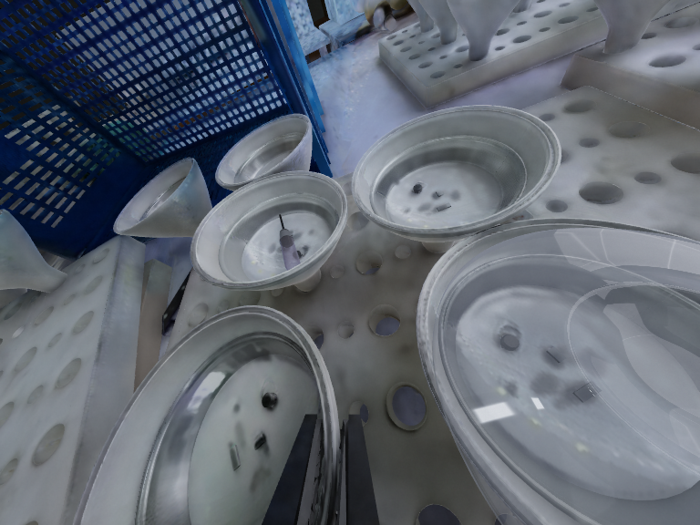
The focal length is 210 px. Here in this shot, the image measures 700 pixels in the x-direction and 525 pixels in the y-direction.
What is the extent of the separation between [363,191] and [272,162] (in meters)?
0.175

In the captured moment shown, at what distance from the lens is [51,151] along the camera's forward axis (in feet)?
1.503

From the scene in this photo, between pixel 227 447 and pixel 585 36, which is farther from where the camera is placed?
pixel 585 36

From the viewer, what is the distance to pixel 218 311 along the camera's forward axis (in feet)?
0.786

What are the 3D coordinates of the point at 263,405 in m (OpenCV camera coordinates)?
(-0.045, 0.075, 0.110)

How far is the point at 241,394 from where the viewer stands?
4.79 inches

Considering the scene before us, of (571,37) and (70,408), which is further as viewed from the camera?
(571,37)

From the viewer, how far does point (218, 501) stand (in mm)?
97

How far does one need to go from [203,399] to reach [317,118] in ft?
1.613

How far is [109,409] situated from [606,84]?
0.655 m

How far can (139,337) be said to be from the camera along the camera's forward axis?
0.858 ft

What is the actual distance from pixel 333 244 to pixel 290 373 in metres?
0.078

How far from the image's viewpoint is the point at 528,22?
374 mm

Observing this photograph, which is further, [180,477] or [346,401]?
[346,401]

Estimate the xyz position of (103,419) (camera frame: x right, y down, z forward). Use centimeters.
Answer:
(-21.5, 13.7, 18.2)

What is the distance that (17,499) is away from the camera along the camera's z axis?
152 millimetres

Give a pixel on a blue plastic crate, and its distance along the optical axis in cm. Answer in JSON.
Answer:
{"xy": [108, 193], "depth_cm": 53.7}

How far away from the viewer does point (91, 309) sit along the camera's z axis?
24.7 centimetres
